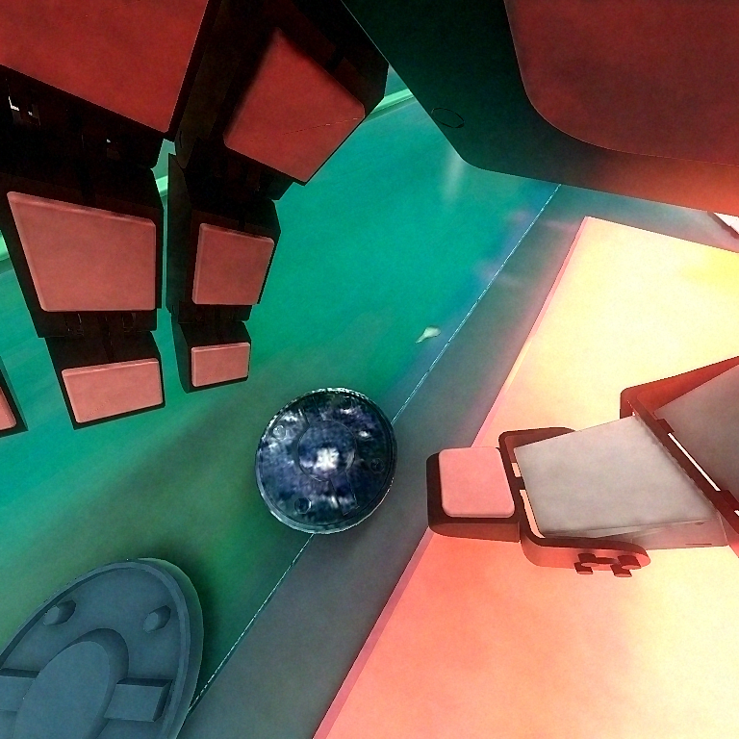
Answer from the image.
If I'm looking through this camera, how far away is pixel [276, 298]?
21.8 centimeters.

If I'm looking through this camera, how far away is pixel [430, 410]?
15.7 centimeters.

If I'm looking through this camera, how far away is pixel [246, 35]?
4.4 centimeters.

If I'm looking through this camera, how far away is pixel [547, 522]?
7.1 centimeters.

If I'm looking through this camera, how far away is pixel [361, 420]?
13.4 centimeters.

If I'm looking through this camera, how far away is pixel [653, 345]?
17.6 centimeters.

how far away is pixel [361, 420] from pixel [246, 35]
12.5 centimeters.

